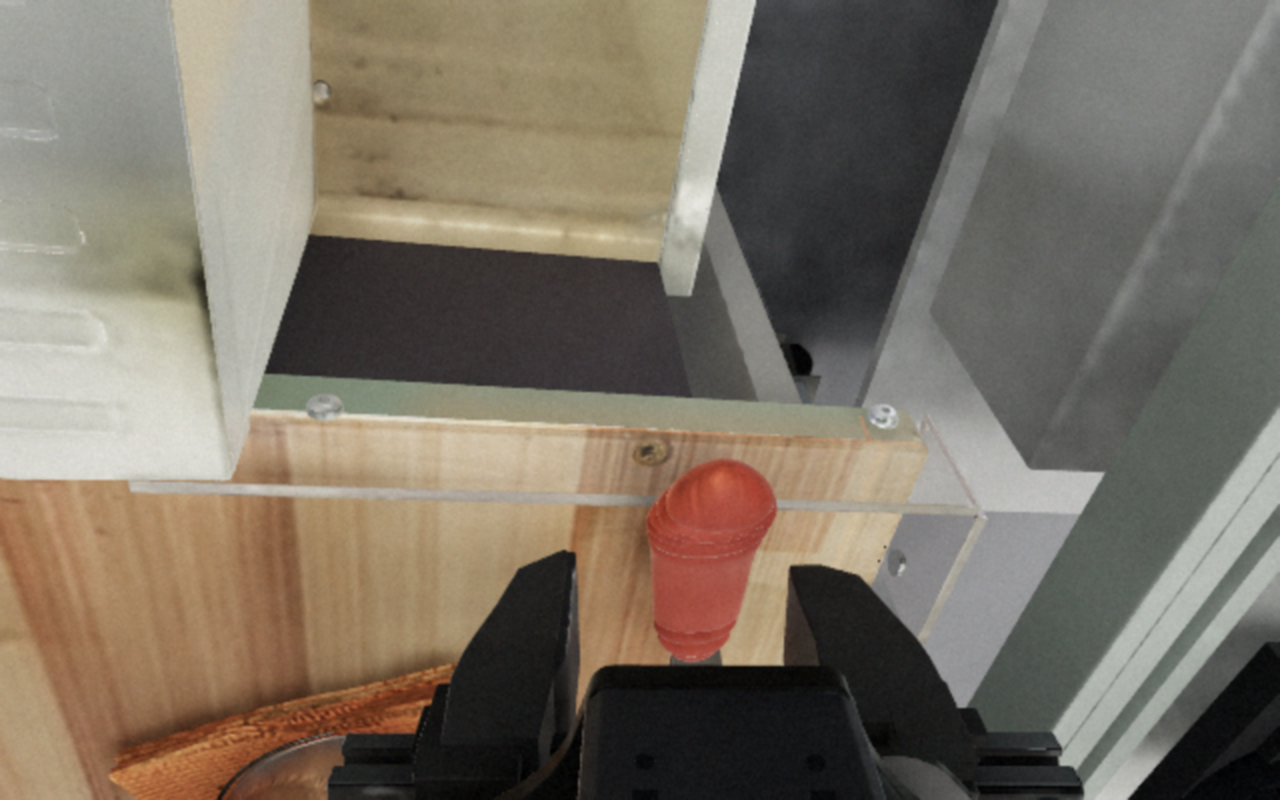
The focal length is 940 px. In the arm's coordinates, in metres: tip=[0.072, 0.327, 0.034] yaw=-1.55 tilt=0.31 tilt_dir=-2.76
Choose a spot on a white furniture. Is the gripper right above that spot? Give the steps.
White furniture: pixel (711, 87)
Spot straight below the gripper: (678, 569)
Gap right in the picture ≈ 0.023 m
Gap up in the picture ≈ 0.052 m
Picture right, in the arm's axes = (cos(yaw), sin(yaw)) = (cos(-1.55), sin(-1.55)) = (0.021, -1.000)
Picture up, in the arm's axes = (-sin(yaw), cos(yaw)) = (1.000, 0.021)
Move = gap right × picture right + gap up × picture up = 0.023 × (0.021, -1.000) + 0.052 × (1.000, 0.021) = (0.052, -0.022) m
New position = tip + move = (0.072, 0.327) + (0.052, -0.022) = (0.124, 0.305) m
Length of the move = √(0.052² + (-0.022)²) = 0.056 m
Lined up (within 0.02 m)? 0.056 ≥ 0.02, so no
